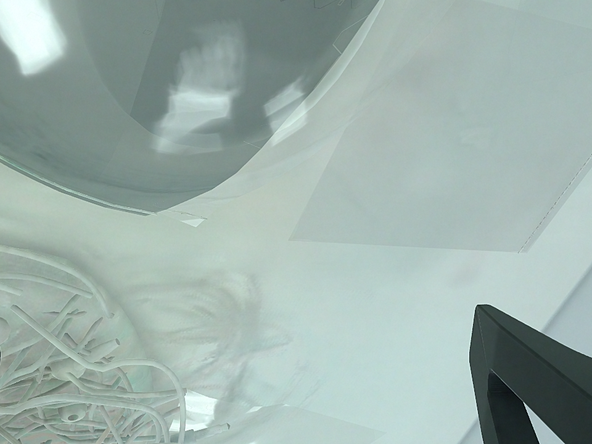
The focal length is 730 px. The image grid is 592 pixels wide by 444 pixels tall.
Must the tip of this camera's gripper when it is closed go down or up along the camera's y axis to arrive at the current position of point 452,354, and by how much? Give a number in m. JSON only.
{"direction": "down", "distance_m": 0.044}

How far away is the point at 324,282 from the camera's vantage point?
0.964ft

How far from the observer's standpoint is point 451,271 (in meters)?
0.315

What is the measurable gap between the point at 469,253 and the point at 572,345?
9.3 cm

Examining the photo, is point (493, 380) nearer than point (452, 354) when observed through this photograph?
Yes

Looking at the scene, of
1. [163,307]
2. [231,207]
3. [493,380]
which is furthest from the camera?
[163,307]

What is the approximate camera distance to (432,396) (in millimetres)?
392

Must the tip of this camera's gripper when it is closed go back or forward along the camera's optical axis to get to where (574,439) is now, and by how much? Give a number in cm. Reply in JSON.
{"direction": "back", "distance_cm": 5.2}

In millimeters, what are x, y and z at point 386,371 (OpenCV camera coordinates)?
(45, 74, 359)

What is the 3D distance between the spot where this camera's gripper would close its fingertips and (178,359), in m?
0.158

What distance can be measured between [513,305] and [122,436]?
19.0cm

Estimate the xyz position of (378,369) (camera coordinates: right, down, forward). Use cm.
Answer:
(4.0, 7.2, 35.5)

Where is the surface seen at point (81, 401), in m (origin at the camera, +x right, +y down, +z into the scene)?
(-0.068, 0.057, 0.231)

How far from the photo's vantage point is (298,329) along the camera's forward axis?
1.023ft

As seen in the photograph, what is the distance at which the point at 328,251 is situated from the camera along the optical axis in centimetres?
28.1

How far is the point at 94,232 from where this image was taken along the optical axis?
239 mm

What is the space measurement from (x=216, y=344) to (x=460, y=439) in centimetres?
21.1

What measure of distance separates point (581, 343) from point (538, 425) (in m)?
0.057

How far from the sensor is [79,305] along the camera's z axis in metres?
0.248

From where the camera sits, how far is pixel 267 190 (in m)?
0.249

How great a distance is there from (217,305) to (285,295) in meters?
0.028

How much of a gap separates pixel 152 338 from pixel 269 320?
4.8 cm

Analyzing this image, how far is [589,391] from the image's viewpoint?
96 millimetres

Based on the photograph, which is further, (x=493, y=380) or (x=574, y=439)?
(x=493, y=380)

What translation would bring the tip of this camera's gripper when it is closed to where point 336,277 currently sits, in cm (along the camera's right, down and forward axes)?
(2.9, 0.0, 14.3)

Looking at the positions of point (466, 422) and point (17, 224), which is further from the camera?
point (466, 422)

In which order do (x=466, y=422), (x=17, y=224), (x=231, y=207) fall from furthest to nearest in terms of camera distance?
(x=466, y=422) → (x=231, y=207) → (x=17, y=224)
